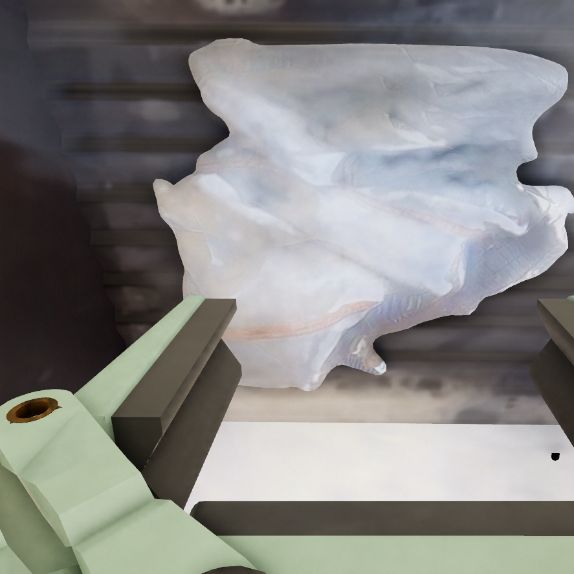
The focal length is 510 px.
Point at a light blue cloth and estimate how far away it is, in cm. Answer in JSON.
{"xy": [378, 134], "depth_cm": 17.0}
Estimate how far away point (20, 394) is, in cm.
18.7
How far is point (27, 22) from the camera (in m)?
0.183
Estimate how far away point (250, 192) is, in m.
0.174
